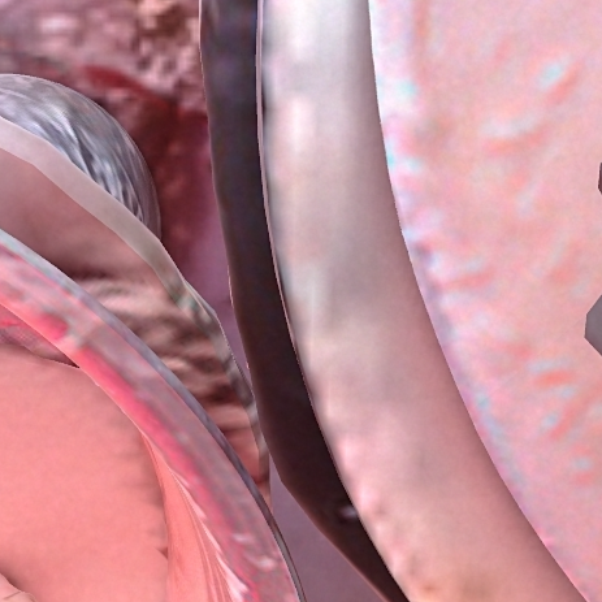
Who is nearer to the camera, the point at (39, 536) or the point at (446, 323)?
Answer: the point at (446, 323)
Guess how far the point at (76, 509) is from the lens. Round it.
Answer: ~0.48 m
What's the depth of the point at (428, 124) in this frame? Round it.
Answer: ~0.15 m
what is distance between the point at (323, 14) and the point at (428, 124)
Round it.
Answer: ~0.02 m
How far from the camera would you say the point at (561, 337) is? Round it.
Answer: ~0.16 m
How far would I have to move to get from the point at (39, 536) to the point at (314, 66) in a straight line? Round it.
Answer: ~0.38 m
What's the depth to the point at (314, 66)? Round it.
Answer: ~0.15 m
